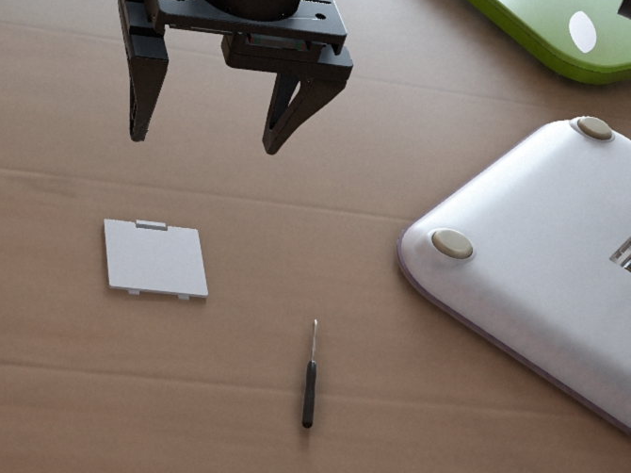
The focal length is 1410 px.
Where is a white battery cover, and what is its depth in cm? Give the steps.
Location: (175, 273)
Edge pixels: (106, 259), (202, 259)
Size in pixels = 202 - 106 = 96 px
Actual size: about 5.9 cm
Depth = focal length * actual size / size in pixels = 1410 * 5.9 / 96 = 86.7 cm
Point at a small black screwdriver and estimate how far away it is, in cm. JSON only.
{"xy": [308, 415], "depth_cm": 76.2}
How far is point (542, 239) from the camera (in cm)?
92.8
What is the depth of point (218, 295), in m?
0.83
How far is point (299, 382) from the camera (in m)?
0.79
